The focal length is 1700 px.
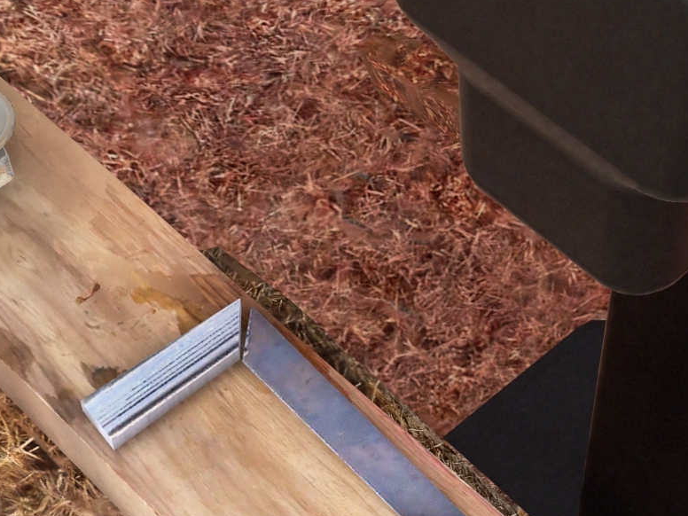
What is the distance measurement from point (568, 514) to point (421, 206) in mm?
673

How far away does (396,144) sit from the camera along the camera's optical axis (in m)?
2.483

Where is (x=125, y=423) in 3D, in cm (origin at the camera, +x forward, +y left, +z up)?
(119.4, 15.4, -11.6)

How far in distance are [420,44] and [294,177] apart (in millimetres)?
261

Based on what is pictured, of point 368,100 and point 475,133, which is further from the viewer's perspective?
point 368,100

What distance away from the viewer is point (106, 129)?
2490 millimetres

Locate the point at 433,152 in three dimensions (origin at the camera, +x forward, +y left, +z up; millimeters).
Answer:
(2472, -130, 154)

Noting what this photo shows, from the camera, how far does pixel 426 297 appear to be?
7.585ft

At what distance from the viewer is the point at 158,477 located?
3.887 feet

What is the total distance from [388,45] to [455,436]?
71.5 cm

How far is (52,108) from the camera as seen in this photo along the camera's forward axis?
8.209 feet

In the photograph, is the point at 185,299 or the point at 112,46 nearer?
the point at 185,299

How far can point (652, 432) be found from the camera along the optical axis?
1.513 m

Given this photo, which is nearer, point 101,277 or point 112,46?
point 101,277

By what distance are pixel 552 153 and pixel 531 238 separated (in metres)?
1.356

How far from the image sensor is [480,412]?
1.944 metres

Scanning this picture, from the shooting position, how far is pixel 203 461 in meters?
1.192
